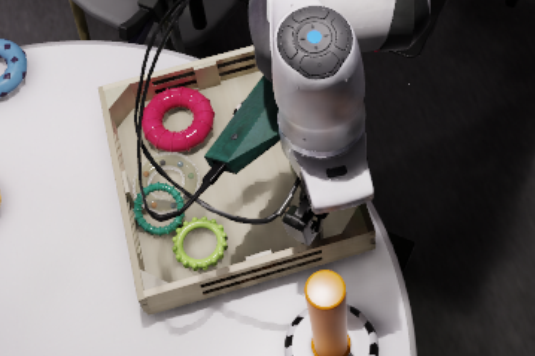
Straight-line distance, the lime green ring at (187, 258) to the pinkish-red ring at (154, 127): 0.6 ft.
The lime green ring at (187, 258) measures 0.2 ft across.
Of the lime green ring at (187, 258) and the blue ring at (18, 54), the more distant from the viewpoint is the blue ring.
